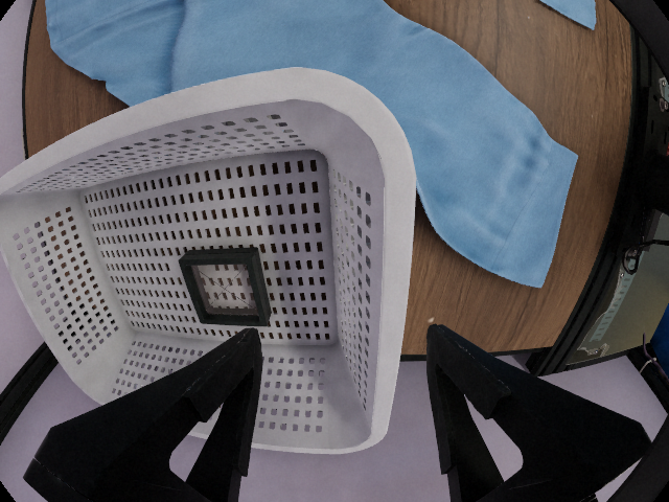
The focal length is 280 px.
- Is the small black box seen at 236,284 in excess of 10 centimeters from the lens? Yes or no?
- yes
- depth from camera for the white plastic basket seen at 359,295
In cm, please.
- 16.3 centimeters
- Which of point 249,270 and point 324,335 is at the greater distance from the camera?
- point 324,335
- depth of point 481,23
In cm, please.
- 14.2 centimeters
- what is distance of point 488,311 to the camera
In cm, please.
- 25.4 centimeters
